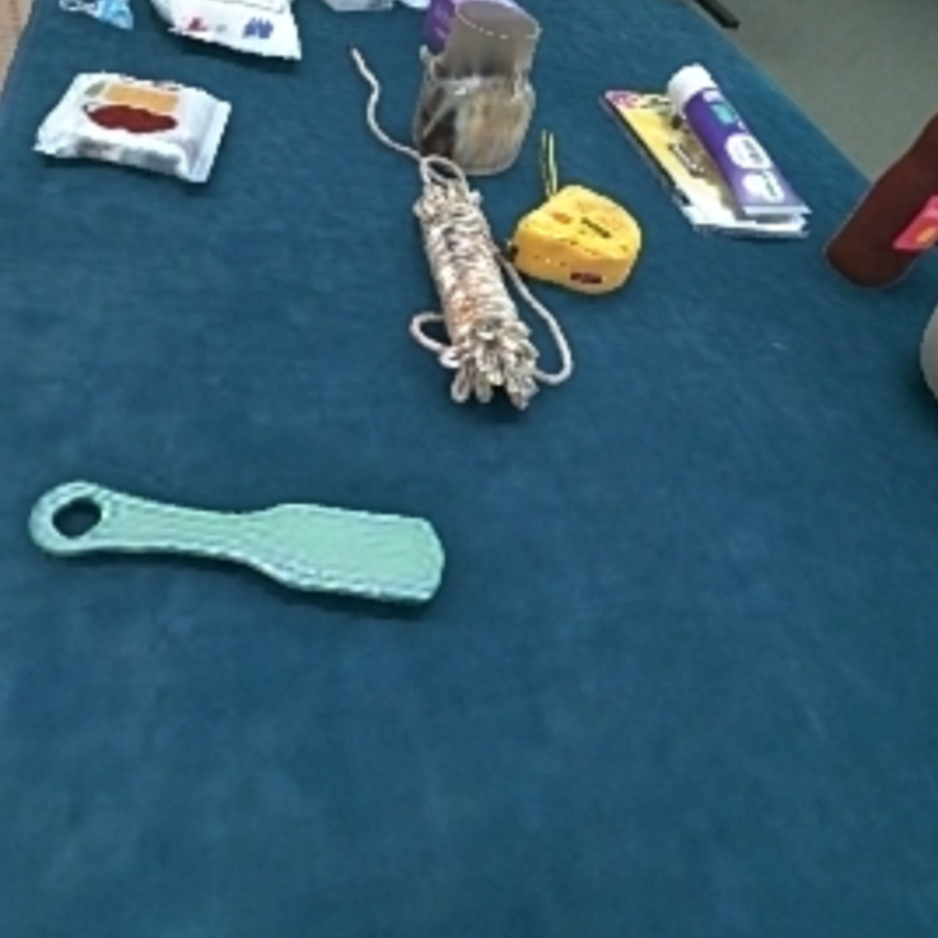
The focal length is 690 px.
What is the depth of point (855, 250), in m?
0.48
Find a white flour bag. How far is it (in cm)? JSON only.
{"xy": [225, 1], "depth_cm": 52.4}
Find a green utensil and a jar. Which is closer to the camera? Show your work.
Green utensil: pixel (404, 572), depth ≈ 26.8 cm
Jar: pixel (488, 61), depth ≈ 44.0 cm
Depths: 26.8 < 44.0
Closer to the camera: green utensil
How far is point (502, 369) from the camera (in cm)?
33.8
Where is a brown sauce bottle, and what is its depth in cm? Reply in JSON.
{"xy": [883, 253], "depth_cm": 47.4}
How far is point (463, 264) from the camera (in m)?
0.37
